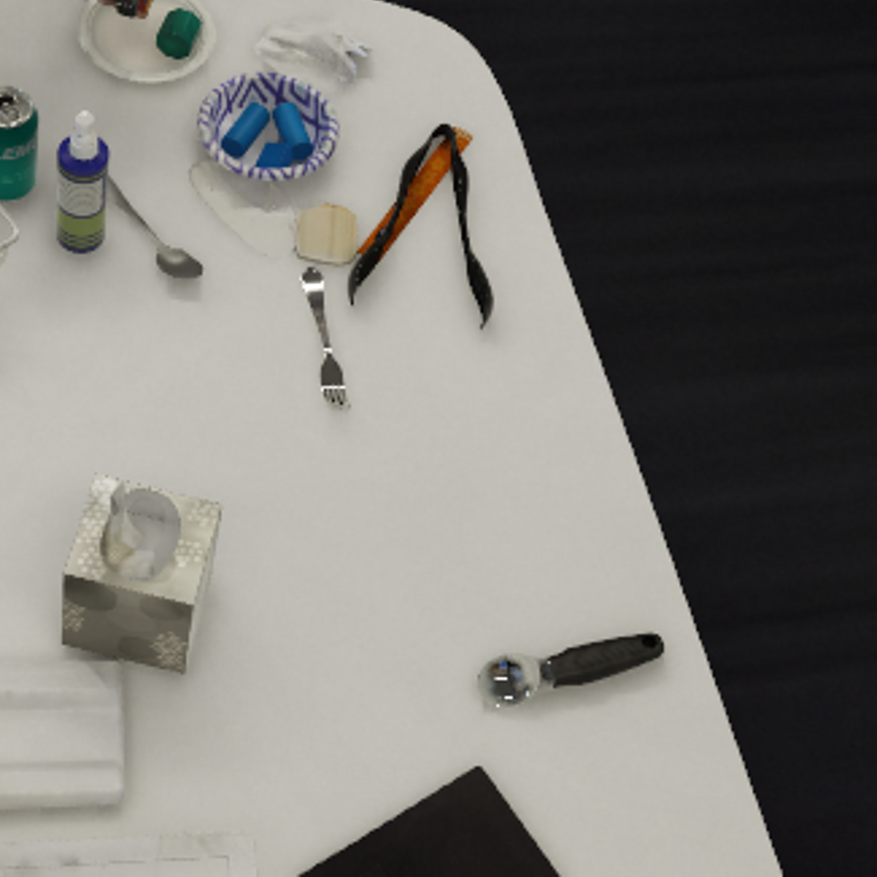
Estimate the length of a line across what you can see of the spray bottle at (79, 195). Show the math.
Physical size ≈ 5.0 cm
Endpoints: (56, 195), (107, 195)
Apparent size = 107 - 56 = 51 px
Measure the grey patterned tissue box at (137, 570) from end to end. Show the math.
Physical size ≈ 16.3 cm
Endpoints: (116, 658), (158, 488)
Apparent size = √((158 - 116)² + (658 - 488)²) = 175 px
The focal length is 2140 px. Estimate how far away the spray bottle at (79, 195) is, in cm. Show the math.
Depth = focal length · physical size / apparent size = 2140 · 5.0 / 51 = 209.8 cm
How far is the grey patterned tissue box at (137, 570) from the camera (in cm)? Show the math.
Depth = focal length · physical size / apparent size = 2140 · 16.3 / 175 = 199.3 cm
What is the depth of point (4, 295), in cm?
215.0
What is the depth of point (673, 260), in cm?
328.4
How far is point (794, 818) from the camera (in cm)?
274.3
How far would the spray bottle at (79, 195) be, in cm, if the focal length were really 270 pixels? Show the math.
Depth = focal length · physical size / apparent size = 270 · 5.0 / 51 = 26.5 cm
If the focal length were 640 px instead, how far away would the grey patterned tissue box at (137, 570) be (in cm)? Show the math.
Depth = focal length · physical size / apparent size = 640 · 16.3 / 175 = 59.6 cm
